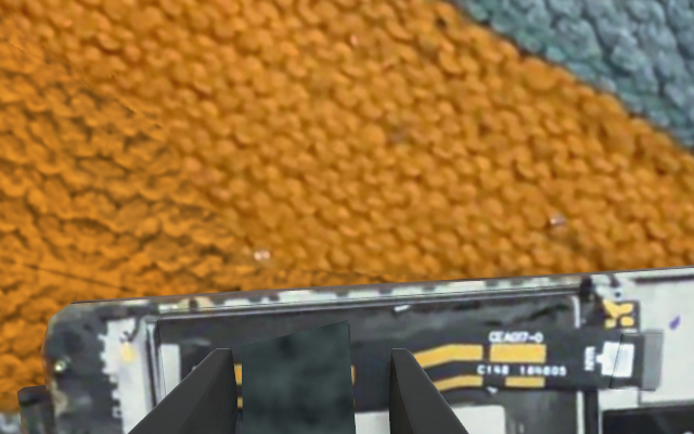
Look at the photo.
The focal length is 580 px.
Q1. How far is the spot at (455, 340) from where the picture was taken?
A1. 109 mm.

Q2. How far is the spot at (11, 160) from where the picture was taken?
A2. 109 mm.

Q3. How far is the spot at (467, 98) from where the picture was taken?
A3. 107 mm.

